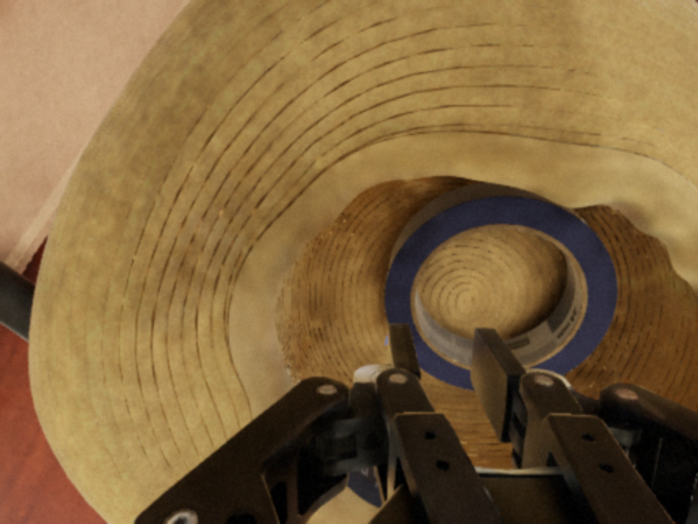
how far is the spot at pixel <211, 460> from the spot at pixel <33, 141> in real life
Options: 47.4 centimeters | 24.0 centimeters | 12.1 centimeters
24.0 centimeters
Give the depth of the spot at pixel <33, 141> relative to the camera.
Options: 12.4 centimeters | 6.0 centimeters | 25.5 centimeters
25.5 centimeters
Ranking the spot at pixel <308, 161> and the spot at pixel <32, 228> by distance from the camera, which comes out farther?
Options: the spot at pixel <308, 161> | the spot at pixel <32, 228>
the spot at pixel <32, 228>
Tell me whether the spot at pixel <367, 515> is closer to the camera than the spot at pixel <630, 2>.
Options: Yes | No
No
